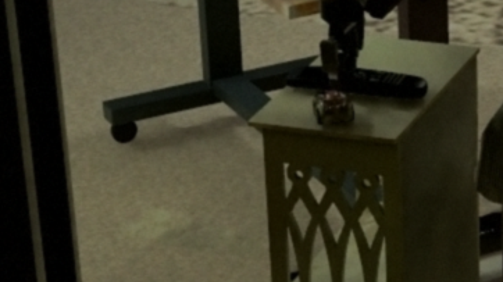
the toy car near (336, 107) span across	6 cm
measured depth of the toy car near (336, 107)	347 cm
